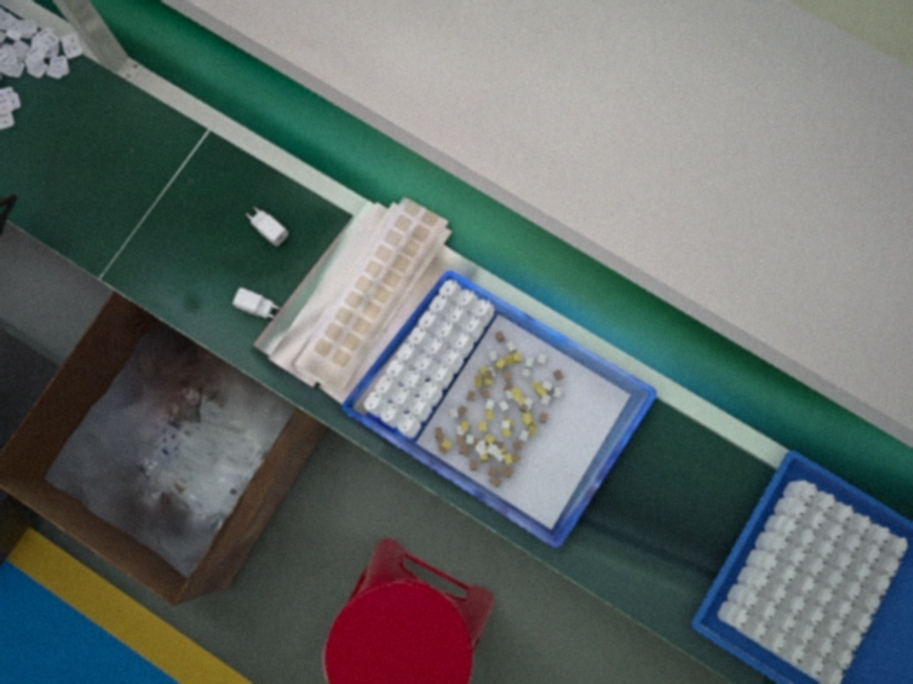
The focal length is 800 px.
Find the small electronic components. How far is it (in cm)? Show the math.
Location: (528, 425)
Opposite edges: (456, 379), (590, 461)
Span in the image = √((590 − 456)² + (461 − 379)²) = 157 px
True span ≈ 27.4 cm
Depth = focal length × true span ÷ span in the image = 800 × 27.4 ÷ 157 = 139.6 cm
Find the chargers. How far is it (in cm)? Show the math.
Location: (806, 592)
Opposite edges: (774, 653), (853, 513)
Span in the image = √((853 − 774)² + (653 − 513)²) = 161 px
True span ≈ 27.0 cm
Depth = focal length × true span ÷ span in the image = 800 × 27.0 ÷ 161 = 134.2 cm
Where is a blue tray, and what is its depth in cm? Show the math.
Location: (612, 442)
Opposite edges: (395, 335), (608, 471)
Span in the image = √((608 − 395)² + (471 − 335)²) = 253 px
True span ≈ 44.1 cm
Depth = focal length × true span ÷ span in the image = 800 × 44.1 ÷ 253 = 139.4 cm
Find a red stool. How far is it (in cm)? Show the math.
Location: (381, 623)
Opposite edges: (346, 603), (472, 671)
Span in the image = √((472 − 346)² + (671 − 603)²) = 143 px
True span ≈ 28.6 cm
Depth = focal length × true span ÷ span in the image = 800 × 28.6 ÷ 143 = 160.0 cm
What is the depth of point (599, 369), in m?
1.436
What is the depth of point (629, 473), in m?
1.404
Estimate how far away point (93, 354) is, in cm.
185.6
